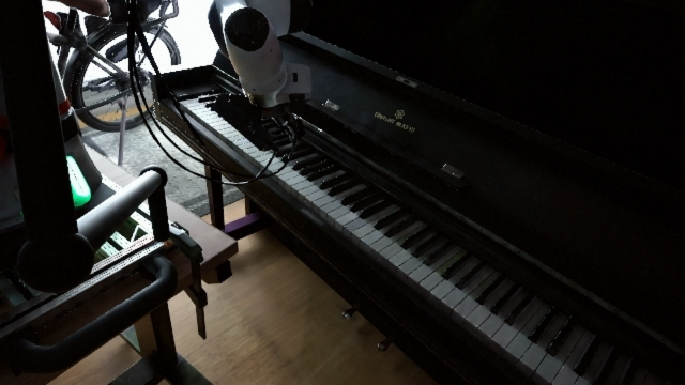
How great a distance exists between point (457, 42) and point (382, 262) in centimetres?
47.0

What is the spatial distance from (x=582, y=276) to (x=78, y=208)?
84.4cm

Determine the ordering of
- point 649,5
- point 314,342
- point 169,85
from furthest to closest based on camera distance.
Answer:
point 314,342, point 169,85, point 649,5

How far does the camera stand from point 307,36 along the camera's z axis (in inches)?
40.63

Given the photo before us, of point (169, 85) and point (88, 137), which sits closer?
point (169, 85)

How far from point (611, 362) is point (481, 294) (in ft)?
0.662

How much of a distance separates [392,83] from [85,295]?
0.693m

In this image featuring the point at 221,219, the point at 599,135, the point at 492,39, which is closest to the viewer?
the point at 599,135

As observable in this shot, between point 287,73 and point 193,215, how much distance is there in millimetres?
331

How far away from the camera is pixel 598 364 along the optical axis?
0.613 m

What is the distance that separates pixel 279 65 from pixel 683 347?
746 mm

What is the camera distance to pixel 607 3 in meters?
0.627

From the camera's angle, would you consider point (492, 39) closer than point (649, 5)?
No

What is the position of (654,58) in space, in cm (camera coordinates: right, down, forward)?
(46.8, -20.1, 60.9)

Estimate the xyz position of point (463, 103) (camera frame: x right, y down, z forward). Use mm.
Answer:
(233, -172, 781)

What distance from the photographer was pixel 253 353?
1.381 m

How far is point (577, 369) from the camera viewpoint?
1.950 ft

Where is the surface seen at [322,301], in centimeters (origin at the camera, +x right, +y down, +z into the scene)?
(-7.7, 42.3, 158.3)

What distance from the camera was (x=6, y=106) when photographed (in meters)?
0.228

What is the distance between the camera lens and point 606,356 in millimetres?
633

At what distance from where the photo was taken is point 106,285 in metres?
0.611

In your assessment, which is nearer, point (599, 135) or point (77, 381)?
point (599, 135)

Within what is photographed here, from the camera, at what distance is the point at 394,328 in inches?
55.92
